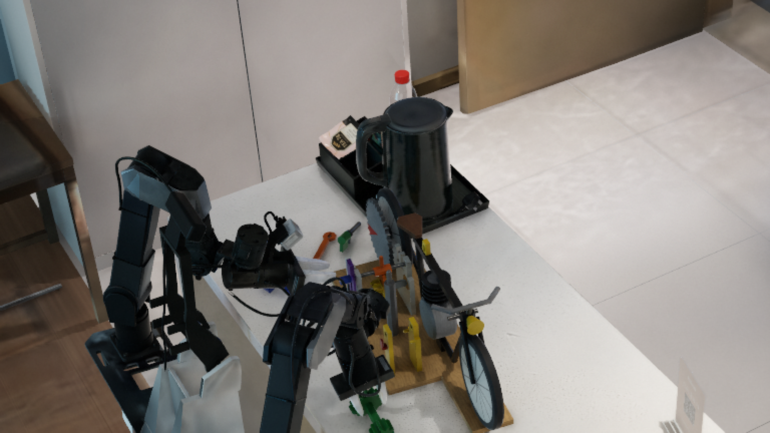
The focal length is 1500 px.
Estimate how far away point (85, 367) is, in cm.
414.7
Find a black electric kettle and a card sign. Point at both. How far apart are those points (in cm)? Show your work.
Black electric kettle: at (425, 152), depth ≈ 305.3 cm
Card sign: at (687, 395), depth ≈ 259.0 cm
Difference across the image ≈ 62.1 cm
Depth difference = 305.3 - 259.0 = 46.3 cm
Straight-line distance = √(difference across the image² + depth difference²) = √(62.1² + 46.3²) = 77.5 cm
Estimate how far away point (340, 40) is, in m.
4.465
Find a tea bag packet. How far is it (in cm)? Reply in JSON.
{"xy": [343, 133], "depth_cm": 331.4}
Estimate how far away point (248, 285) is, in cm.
274.3
